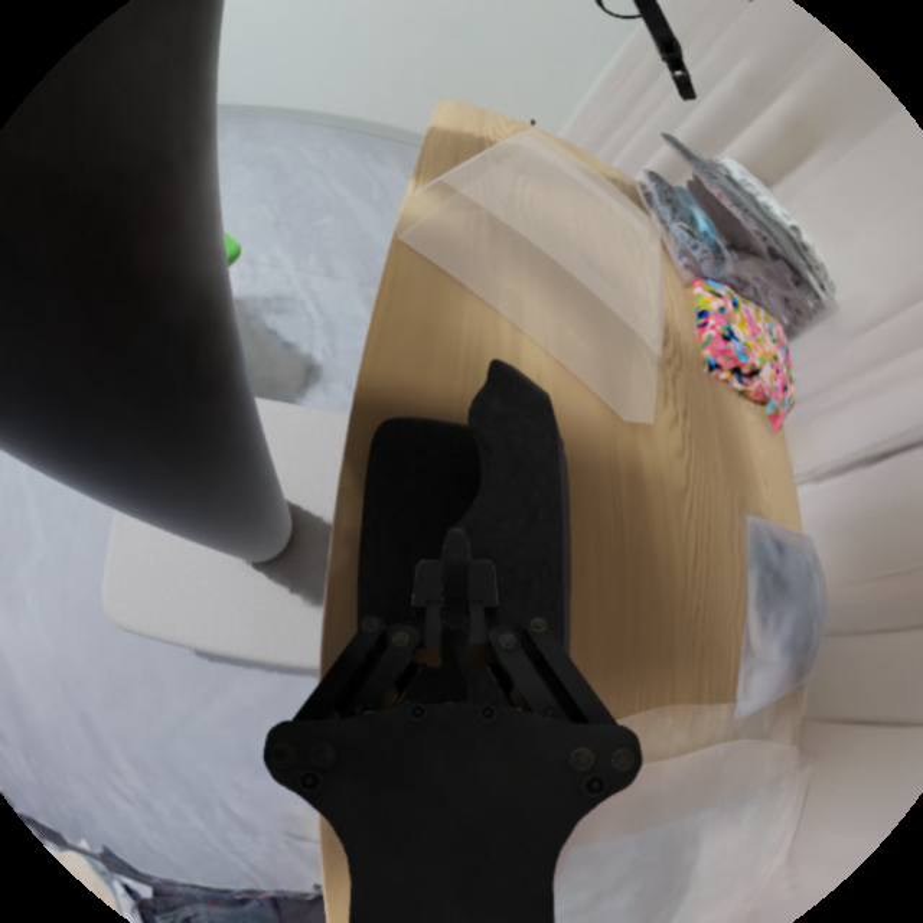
Is the frosted bag located at (x=798, y=603) on the left or right of the gripper as seen in the photo?
a. left
b. right
b. right
Would you say the clear plastic bag located at (x=535, y=258) is left or right of the gripper?
a. left
b. right
b. right
Along the gripper's forward direction, how far do the fingertips have left to the clear plastic bag located at (x=535, y=258)?
a. 0.165 meters
b. 0.296 meters
b. 0.296 meters
How far does the TCP still need to travel forward to reach the level of the frosted bag located at (x=798, y=603)?
a. 0.051 meters
b. 0.078 meters
a. 0.051 meters
